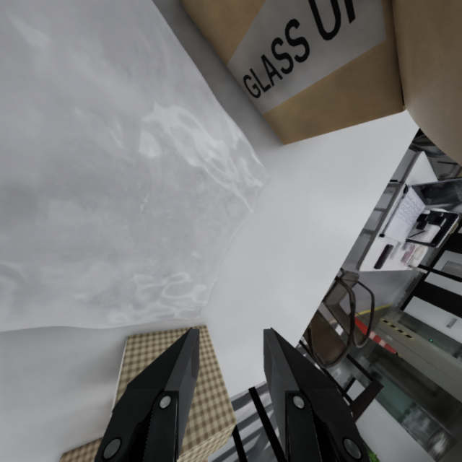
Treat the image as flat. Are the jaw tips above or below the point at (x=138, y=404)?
above

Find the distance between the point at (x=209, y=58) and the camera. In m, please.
0.115

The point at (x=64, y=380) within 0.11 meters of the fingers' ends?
no

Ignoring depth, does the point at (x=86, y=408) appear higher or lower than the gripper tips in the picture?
lower

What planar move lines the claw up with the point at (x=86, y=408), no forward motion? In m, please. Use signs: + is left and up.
(0.180, -0.140)

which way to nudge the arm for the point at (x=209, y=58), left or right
left

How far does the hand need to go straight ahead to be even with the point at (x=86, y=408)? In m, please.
0.081

